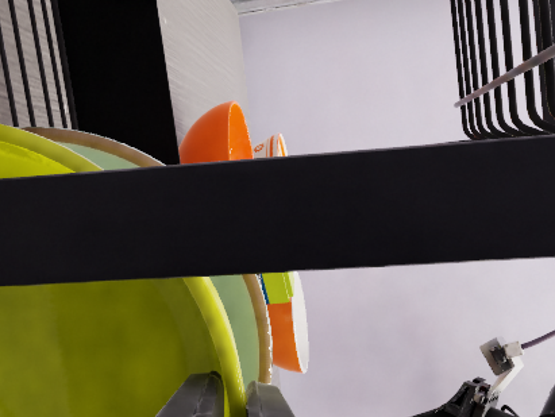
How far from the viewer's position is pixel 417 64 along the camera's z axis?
3.481ft

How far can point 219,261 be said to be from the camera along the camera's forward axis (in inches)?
3.13

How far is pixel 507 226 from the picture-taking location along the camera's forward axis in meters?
0.075

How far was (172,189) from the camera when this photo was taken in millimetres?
80

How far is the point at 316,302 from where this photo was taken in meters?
1.080

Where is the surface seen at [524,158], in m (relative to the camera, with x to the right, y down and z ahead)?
(0.024, -0.005, 0.075)

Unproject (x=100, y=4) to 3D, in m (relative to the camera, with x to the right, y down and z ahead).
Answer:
(-0.080, -0.091, 0.358)

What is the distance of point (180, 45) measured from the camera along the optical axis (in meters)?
0.696

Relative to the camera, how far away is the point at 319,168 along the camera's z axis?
0.077 metres

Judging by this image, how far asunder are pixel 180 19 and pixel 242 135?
13.5 cm

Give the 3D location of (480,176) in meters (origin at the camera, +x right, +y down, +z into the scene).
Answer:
(0.020, -0.003, 0.075)

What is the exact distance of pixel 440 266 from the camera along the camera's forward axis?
1.058 m

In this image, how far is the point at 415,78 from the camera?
1.061m
